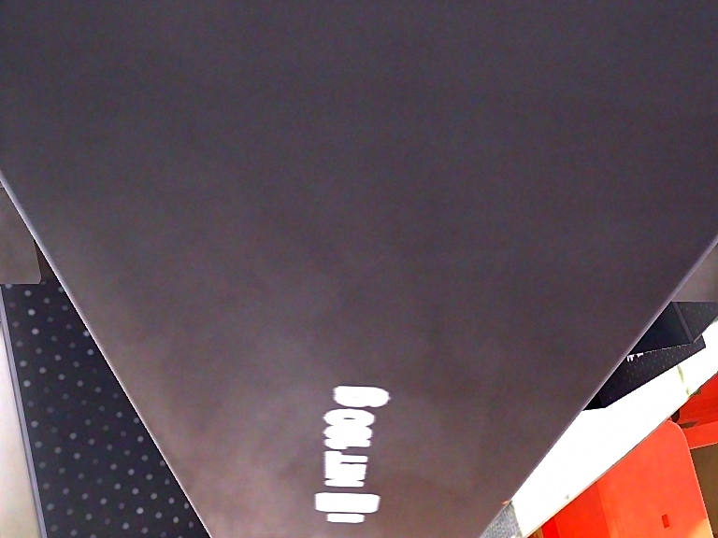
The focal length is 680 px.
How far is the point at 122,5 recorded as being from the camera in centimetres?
3.6

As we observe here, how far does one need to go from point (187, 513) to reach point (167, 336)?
0.152 meters

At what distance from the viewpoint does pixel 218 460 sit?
9.8 cm

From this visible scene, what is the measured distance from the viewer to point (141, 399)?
81 millimetres

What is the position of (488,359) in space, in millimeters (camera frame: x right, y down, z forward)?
(13, 9, 70)

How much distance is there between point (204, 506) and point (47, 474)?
0.084 m

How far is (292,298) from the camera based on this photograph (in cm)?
6.1

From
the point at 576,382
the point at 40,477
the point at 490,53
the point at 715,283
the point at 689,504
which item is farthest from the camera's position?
the point at 689,504

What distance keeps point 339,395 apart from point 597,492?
0.991m

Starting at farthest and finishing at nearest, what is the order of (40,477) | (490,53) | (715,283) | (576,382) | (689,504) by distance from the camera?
(689,504) > (40,477) > (715,283) > (576,382) > (490,53)

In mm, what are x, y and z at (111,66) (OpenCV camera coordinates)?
(-15, -12, 40)

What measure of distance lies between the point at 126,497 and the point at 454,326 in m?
0.159

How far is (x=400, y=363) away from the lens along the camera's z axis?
7.1cm

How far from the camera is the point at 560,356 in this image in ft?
0.227

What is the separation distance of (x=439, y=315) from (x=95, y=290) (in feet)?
0.102

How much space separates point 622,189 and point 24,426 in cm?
17.8

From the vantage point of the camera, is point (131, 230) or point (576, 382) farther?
point (576, 382)

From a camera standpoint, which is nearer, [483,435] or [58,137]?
[58,137]

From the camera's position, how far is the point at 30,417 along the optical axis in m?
0.182

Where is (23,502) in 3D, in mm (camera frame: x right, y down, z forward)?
(-93, 65, 187)

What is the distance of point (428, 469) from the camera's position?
3.91 inches

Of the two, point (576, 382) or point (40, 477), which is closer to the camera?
point (576, 382)

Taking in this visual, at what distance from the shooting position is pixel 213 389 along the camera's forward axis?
0.077 meters
